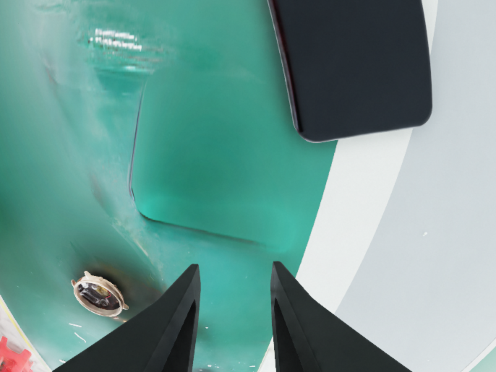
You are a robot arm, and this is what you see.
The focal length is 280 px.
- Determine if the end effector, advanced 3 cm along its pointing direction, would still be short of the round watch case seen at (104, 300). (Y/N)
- Y.
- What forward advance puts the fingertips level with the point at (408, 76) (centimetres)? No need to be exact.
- 5 cm.
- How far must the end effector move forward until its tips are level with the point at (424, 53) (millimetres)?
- 46 mm.
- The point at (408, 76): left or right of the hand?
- Right.
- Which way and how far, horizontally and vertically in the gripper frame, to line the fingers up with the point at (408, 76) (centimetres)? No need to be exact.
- Right 9 cm / up 8 cm.
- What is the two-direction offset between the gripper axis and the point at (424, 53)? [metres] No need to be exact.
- Right 0.09 m / up 0.10 m.
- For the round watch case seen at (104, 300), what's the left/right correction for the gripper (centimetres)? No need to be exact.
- Left 11 cm.
